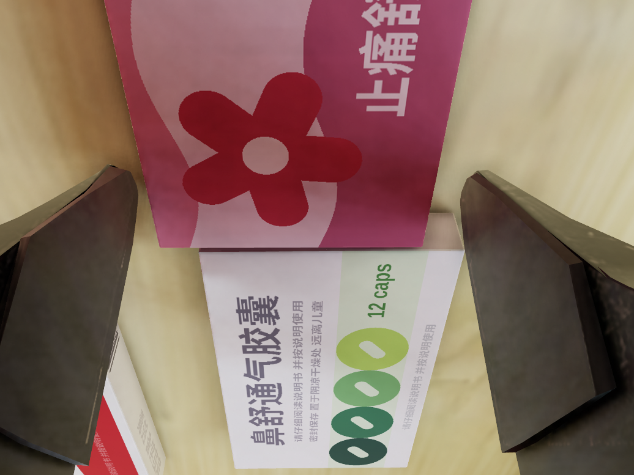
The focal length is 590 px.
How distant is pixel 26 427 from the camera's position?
9.4cm

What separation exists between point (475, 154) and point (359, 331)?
64 millimetres

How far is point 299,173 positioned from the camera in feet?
0.450

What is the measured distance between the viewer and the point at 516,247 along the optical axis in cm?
11.2

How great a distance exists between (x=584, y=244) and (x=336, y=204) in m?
0.062

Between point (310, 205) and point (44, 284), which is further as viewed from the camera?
point (310, 205)

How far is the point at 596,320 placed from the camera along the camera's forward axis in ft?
0.286

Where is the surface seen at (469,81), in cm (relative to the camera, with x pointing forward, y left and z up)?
(14.5, -3.7, 3.8)

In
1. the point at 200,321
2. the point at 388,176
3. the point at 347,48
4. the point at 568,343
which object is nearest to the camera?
the point at 568,343

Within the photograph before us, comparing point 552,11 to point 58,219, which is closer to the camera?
point 58,219

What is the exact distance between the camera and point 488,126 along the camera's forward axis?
6.05 inches

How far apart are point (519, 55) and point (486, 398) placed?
0.151 metres

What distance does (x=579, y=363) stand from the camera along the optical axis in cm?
8.8

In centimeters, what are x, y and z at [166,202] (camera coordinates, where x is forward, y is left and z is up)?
(14.2, 3.6, 0.9)

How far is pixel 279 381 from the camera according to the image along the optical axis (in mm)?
203

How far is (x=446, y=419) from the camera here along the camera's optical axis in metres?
0.254

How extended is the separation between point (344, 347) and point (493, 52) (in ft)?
0.324

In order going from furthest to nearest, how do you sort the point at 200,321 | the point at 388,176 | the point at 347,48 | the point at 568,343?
1. the point at 200,321
2. the point at 388,176
3. the point at 347,48
4. the point at 568,343

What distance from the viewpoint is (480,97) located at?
0.485 ft

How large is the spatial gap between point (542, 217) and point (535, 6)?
2.10 inches

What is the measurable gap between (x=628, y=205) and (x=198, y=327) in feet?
0.465

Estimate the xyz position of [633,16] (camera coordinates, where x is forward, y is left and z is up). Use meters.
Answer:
(0.135, -0.071, 0.049)
